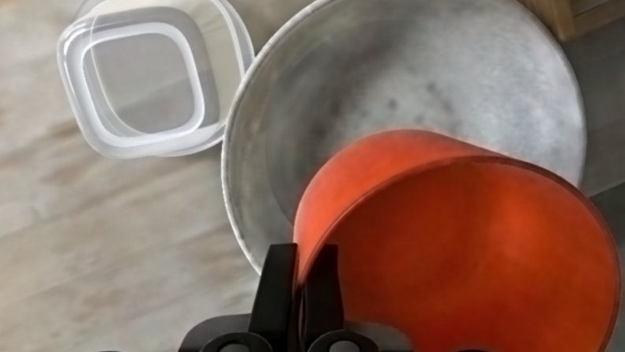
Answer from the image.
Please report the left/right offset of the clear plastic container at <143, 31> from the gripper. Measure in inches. Left 2.1 in.
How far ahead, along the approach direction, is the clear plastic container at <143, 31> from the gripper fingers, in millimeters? 57 mm.
